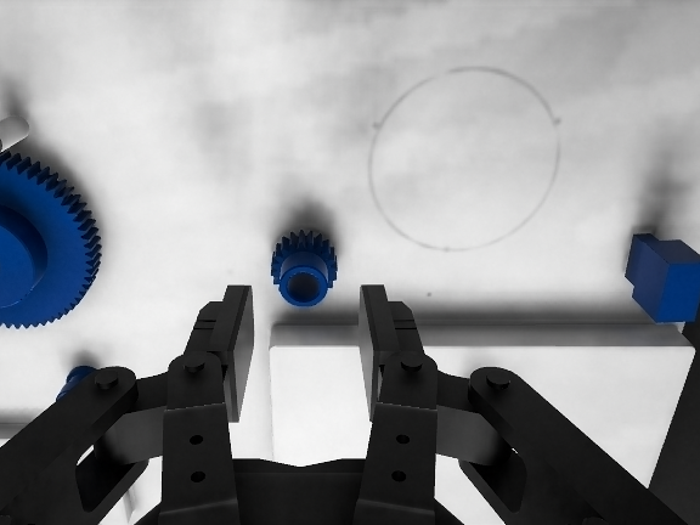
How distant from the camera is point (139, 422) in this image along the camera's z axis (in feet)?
0.42

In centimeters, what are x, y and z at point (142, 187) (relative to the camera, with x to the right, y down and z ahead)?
(-6.8, -2.5, 19.3)

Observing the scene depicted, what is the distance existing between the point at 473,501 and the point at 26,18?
0.769ft

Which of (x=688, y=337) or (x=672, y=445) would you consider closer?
(x=688, y=337)

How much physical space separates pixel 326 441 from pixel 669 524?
14.4 centimetres

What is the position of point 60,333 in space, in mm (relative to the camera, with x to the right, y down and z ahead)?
(-108, 27, 217)

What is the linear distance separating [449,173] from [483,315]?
0.188 feet

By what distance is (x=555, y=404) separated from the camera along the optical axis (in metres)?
0.23

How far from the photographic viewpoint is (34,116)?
181 mm

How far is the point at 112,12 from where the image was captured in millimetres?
169

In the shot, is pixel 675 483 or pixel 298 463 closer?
pixel 298 463

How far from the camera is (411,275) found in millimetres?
213

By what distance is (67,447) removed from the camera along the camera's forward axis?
0.11m

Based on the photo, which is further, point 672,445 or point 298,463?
point 672,445

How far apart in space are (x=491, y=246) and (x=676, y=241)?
0.188ft

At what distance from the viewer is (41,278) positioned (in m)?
0.20

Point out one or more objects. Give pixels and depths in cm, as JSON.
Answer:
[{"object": "small blue gear", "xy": [299, 255], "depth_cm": 19.2}, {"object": "blue peg", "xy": [677, 284], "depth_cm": 18.9}]

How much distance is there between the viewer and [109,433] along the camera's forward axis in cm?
12.8
